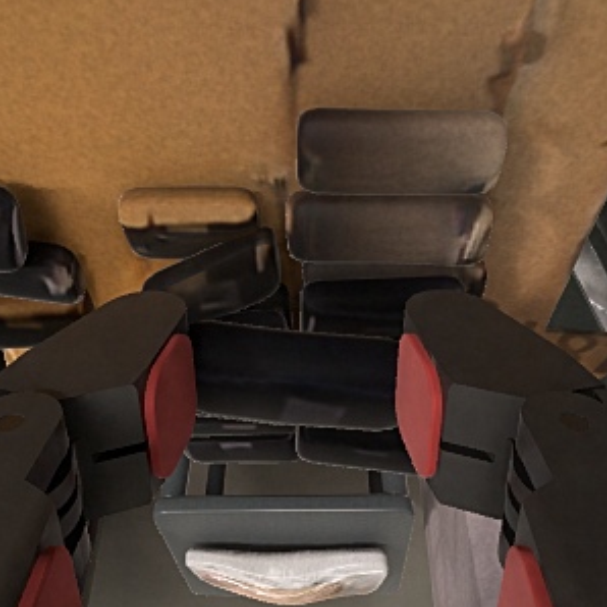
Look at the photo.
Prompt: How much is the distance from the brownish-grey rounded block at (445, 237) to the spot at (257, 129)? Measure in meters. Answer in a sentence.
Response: I get 0.095 m.

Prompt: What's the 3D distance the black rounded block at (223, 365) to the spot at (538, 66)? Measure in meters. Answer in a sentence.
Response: I'd say 0.170 m.

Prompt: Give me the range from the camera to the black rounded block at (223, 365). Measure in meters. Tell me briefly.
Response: Roughly 0.178 m.

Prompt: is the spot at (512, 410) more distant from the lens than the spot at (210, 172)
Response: No.

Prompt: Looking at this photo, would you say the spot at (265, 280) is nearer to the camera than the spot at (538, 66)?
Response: No.

